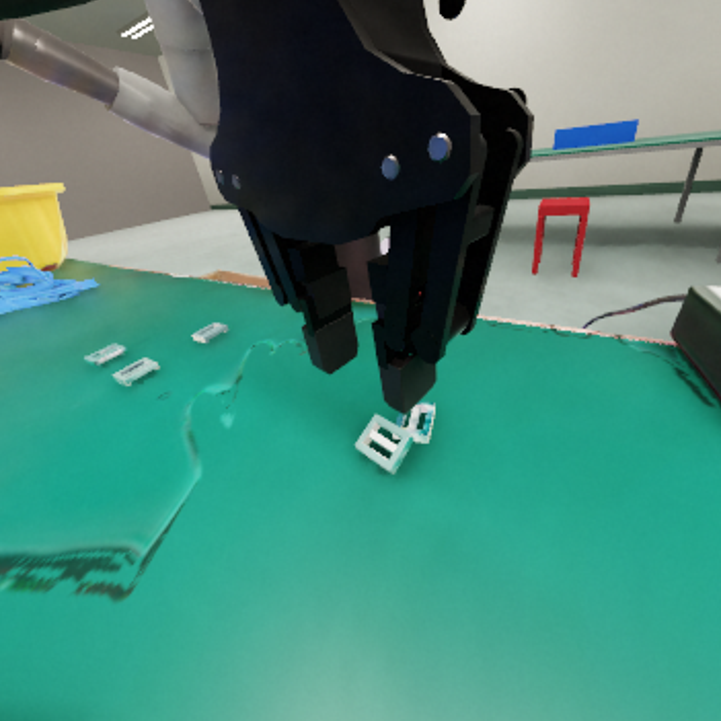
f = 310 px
<question>Depth estimate for the spot at pixel x=440, y=498, please. Answer in centimeters.</question>
<answer>11.8 cm</answer>
<question>closer to camera: the plastic clip at pixel x=407, y=442 or the spot at pixel x=319, y=261?</question>
<answer>the spot at pixel x=319, y=261</answer>
<question>Please estimate how far the spot at pixel x=319, y=261 lies from the plastic clip at pixel x=407, y=442. Answer in centimeters.</question>
<answer>7.7 cm</answer>
<question>Hey, which is nearer the camera, the spot at pixel x=701, y=494 or the spot at pixel x=208, y=454?</question>
<answer>the spot at pixel x=701, y=494</answer>
